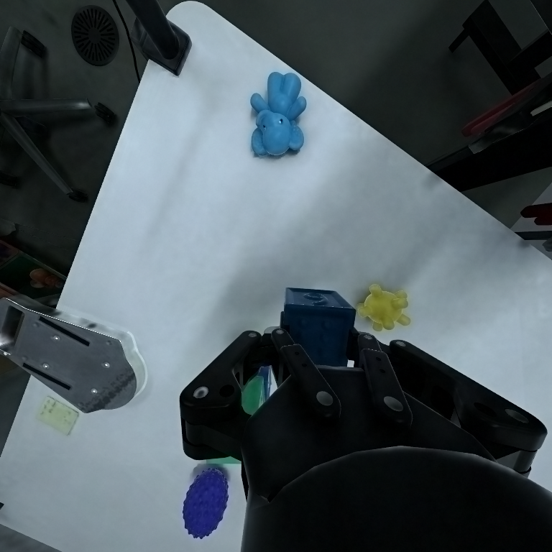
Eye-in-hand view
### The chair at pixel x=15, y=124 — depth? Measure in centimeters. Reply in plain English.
Estimated at 70.9 centimetres.

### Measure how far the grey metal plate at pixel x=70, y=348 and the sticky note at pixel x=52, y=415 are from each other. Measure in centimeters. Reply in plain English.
They're about 20.9 centimetres apart.

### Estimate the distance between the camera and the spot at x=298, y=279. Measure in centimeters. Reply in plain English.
The camera is 29.4 centimetres from the spot at x=298, y=279.

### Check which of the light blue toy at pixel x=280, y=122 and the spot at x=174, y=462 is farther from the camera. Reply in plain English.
I think the spot at x=174, y=462.

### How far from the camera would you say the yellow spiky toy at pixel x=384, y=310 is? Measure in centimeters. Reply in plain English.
It's roughly 24.3 centimetres from the lens.

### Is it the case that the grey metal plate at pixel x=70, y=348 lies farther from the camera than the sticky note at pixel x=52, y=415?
No

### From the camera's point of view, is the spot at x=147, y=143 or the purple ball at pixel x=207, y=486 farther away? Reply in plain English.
The farther one is the purple ball at pixel x=207, y=486.

